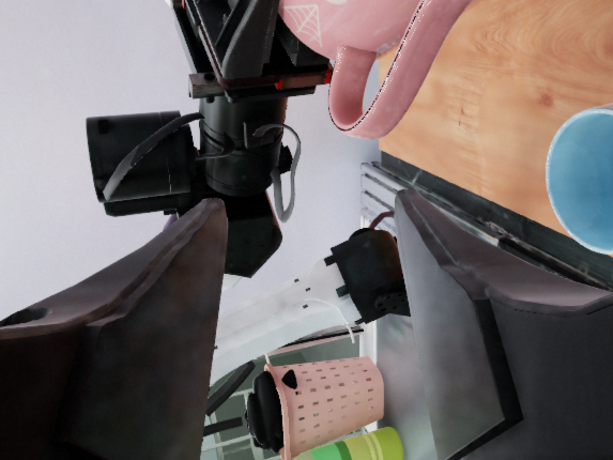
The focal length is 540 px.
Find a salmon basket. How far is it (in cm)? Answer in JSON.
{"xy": [319, 377], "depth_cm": 90.1}
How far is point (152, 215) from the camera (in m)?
0.804
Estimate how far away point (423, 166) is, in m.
0.705
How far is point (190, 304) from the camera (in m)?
0.116
